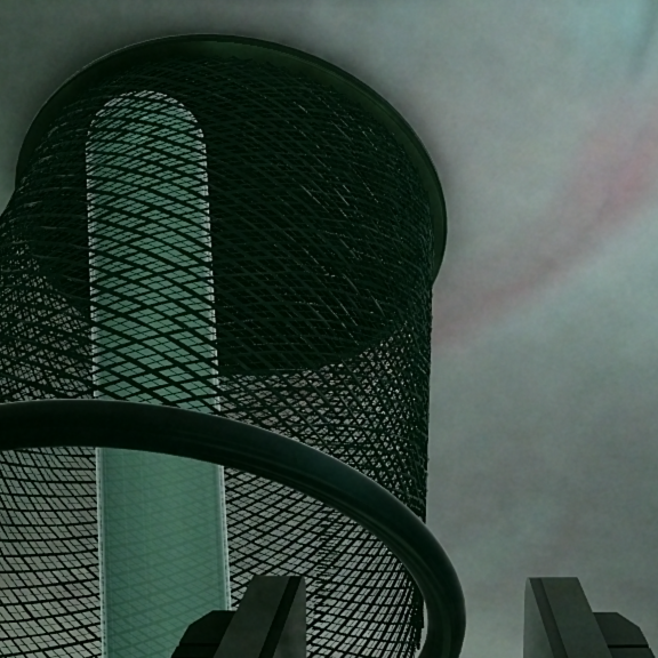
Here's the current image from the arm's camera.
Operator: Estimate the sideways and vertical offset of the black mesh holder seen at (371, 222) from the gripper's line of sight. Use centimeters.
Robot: left: 0.7 centimetres and up: 5.7 centimetres
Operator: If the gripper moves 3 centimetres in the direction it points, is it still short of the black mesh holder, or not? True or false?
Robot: true
